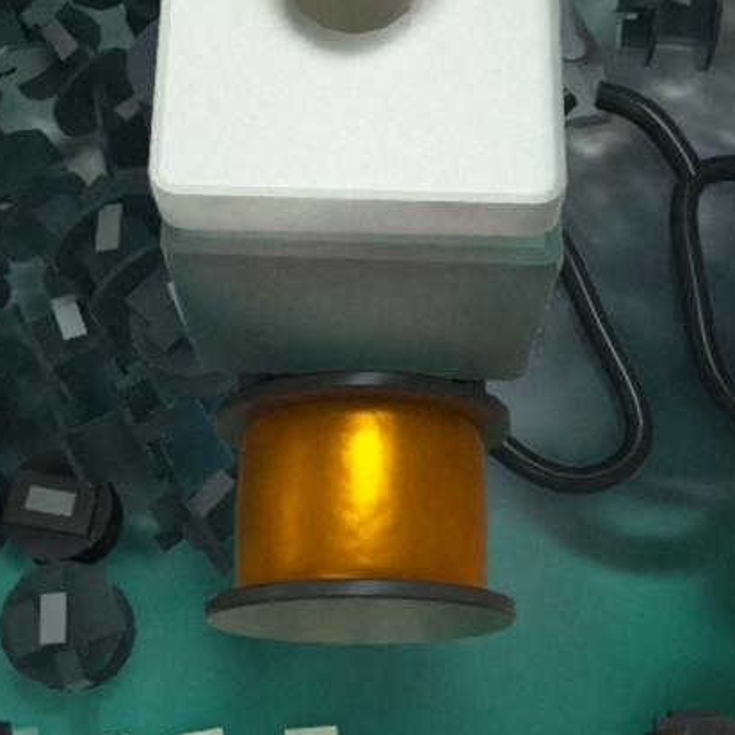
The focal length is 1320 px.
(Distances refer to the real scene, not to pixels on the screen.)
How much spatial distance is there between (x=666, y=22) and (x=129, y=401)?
0.191 meters

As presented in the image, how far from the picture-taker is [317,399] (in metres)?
0.116

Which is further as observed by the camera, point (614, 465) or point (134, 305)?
point (614, 465)

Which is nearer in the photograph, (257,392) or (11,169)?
(257,392)

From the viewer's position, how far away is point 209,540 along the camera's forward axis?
1.092 ft

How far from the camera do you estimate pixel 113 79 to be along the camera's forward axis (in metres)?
0.386

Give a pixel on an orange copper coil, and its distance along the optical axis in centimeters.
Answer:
(317, 561), 11.1 centimeters

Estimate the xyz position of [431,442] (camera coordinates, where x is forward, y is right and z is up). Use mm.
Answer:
(115, 6, -7)

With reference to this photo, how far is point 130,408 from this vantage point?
346 mm

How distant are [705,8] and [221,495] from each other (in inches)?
7.92

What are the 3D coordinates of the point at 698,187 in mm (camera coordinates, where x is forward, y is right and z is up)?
(381, 96, 52)

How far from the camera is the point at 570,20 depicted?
15.84 inches

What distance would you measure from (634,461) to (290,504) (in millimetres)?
253

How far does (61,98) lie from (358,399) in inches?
11.12

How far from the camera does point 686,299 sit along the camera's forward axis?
370mm

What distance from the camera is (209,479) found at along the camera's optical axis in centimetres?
34.4

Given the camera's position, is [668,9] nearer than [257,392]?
No

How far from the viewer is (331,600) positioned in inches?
4.24
